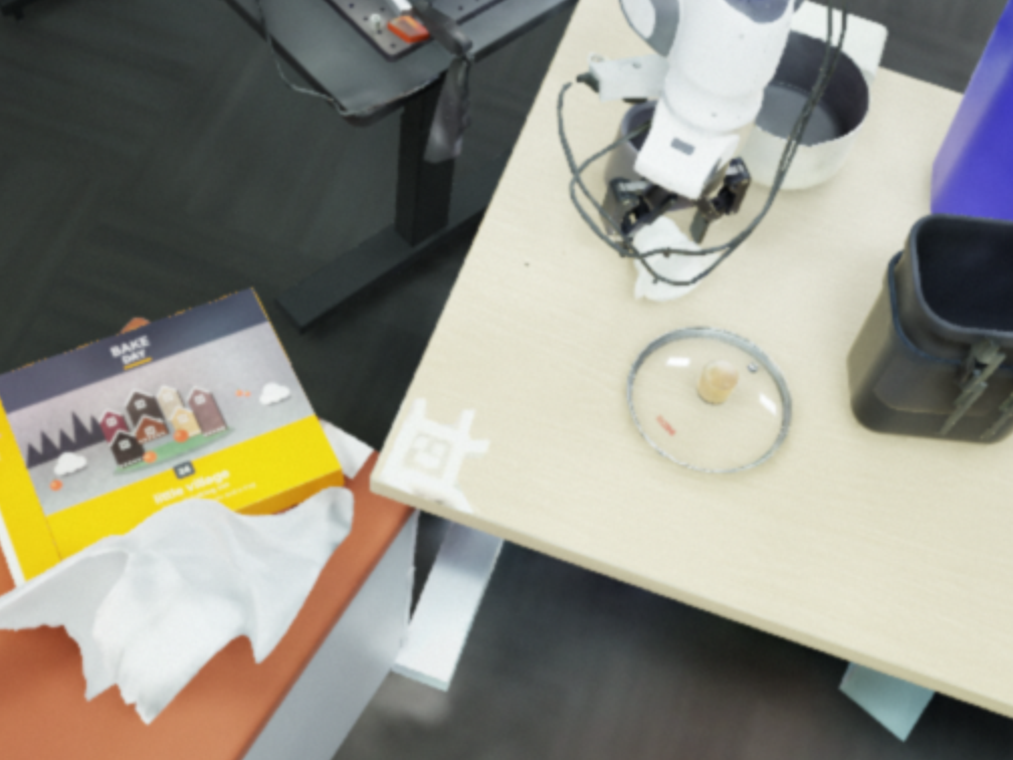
For the glass saucepan lid @ (688, 397), the width is 0.17 m.
The black waste bin @ (883, 340) is at a depth of 1.23 m.
